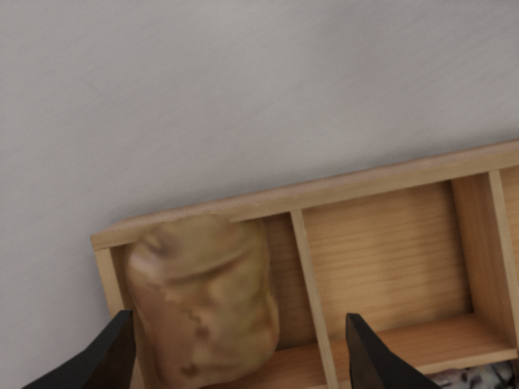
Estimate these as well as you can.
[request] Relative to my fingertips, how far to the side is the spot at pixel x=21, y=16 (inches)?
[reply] 4.0 inches to the left, more or less.
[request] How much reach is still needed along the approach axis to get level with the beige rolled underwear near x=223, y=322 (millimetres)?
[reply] 41 millimetres in the pointing direction.
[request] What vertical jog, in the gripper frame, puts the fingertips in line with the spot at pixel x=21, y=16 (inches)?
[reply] Move the gripper 4.6 inches up.
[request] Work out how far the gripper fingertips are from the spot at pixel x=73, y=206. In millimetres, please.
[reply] 127 millimetres in a straight line.
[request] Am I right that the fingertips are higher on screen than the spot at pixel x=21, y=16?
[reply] Nope.
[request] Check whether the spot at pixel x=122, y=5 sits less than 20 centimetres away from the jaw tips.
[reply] Yep.
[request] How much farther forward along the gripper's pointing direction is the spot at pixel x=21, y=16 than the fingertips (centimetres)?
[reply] Something like 9.5 centimetres.
